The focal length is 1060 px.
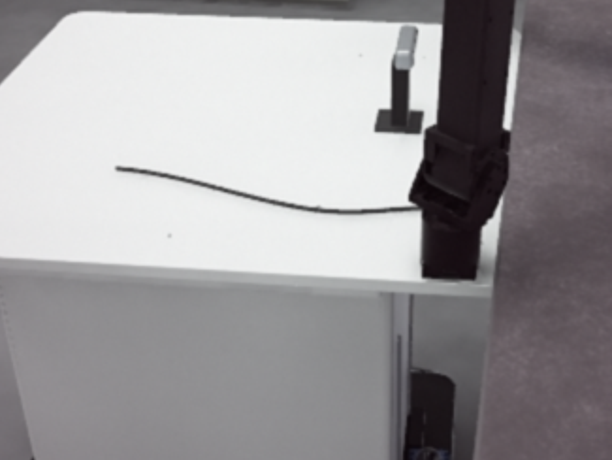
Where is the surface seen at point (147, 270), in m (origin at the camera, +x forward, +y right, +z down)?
(1.101, -0.162, 0.041)

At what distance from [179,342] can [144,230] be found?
22.5 centimetres

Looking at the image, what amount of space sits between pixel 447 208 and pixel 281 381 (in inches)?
15.68

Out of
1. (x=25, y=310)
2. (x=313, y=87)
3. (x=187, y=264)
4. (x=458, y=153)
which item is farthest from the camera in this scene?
(x=313, y=87)

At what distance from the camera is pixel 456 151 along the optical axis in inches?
39.07

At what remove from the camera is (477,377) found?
2.04 meters

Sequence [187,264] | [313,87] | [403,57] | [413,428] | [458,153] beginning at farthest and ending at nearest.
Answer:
[413,428] → [313,87] → [403,57] → [187,264] → [458,153]

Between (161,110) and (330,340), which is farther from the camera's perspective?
(161,110)

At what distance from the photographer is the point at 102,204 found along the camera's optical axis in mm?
1202

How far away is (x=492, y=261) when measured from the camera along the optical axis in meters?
1.08

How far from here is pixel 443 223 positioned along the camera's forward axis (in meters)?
1.03

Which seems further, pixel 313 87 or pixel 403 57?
pixel 313 87

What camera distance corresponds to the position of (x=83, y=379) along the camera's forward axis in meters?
1.39

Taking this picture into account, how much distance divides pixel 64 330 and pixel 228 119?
1.101 feet

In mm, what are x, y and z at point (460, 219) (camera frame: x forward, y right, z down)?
(1009, 148, -10)

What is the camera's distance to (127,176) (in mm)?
1253

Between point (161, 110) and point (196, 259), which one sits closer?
point (196, 259)

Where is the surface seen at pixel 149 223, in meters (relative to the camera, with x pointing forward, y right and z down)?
(1.165, -0.170, -0.007)

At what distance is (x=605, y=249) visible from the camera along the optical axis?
1076mm

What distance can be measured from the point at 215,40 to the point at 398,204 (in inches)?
21.29

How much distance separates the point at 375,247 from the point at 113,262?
0.889ft

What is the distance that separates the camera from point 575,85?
1.41 metres

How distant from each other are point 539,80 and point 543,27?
19.2 cm
